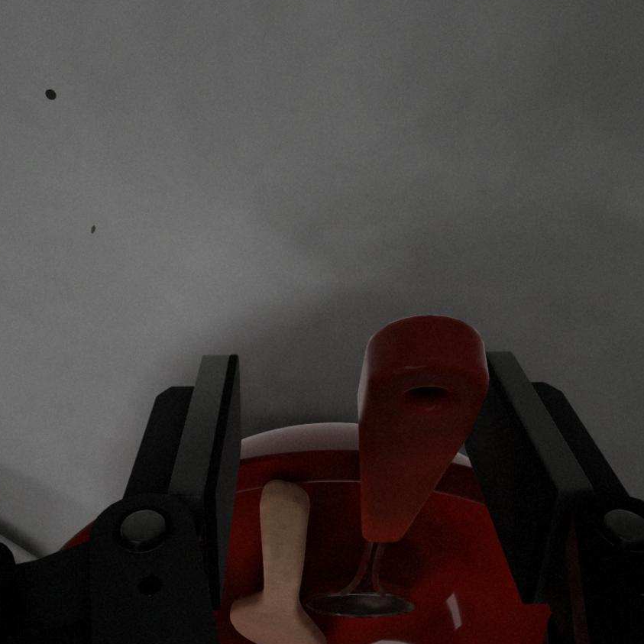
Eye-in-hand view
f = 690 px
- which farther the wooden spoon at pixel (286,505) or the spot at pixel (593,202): The spot at pixel (593,202)
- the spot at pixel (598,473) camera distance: 9.6 cm
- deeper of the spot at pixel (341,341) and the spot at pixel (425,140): The spot at pixel (341,341)
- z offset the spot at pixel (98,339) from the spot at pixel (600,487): 9.1 cm
